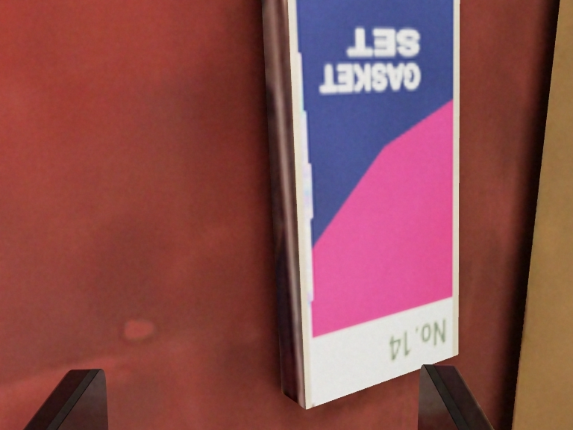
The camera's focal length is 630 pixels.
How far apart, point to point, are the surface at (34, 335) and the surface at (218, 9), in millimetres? 143 millimetres
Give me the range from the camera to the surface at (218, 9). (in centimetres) 25.2 centimetres
